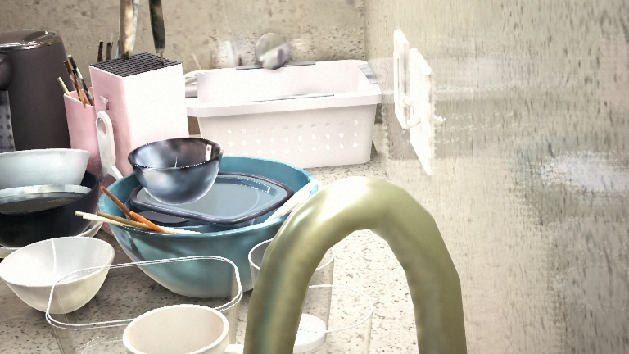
(1) what is distance of the small dark bowl near (183, 160) to the camera
Report lengths in millimetres. Just the number.
Solution: 1184
(2) How far is the point at (170, 70) from me, looking through this camera, in millimetres? Just the number.
Solution: 1194
(3) Which one's further back, the point at (482, 32) or the white utensil near (282, 211)?
Solution: white utensil near (282, 211)
(4) Which is nearer to the camera, would you say: the point at (316, 217) or the point at (223, 249)?
Solution: point at (316, 217)
(5) Need the farther of the point at (362, 118) and the point at (573, 80) from the camera.
Solution: point at (362, 118)
(6) How far does the point at (214, 14) lie from the point of view of this shot, in millimetres? Just the number.
Solution: 1599
